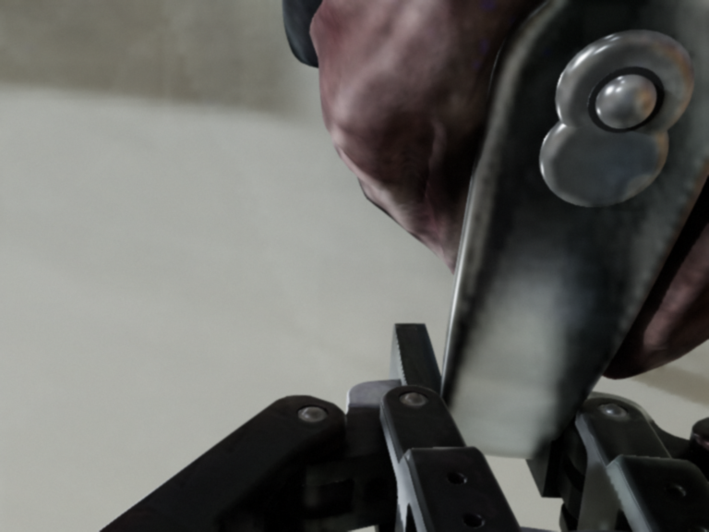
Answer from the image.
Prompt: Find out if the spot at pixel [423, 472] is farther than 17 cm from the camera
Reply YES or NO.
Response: NO

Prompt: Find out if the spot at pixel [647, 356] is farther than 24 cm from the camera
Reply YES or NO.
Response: NO

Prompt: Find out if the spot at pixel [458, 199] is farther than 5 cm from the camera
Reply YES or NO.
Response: YES

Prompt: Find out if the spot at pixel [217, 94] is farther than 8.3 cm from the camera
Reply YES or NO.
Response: YES

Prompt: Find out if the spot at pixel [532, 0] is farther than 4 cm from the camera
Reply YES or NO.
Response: YES

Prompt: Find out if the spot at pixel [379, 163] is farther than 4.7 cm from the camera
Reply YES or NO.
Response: YES

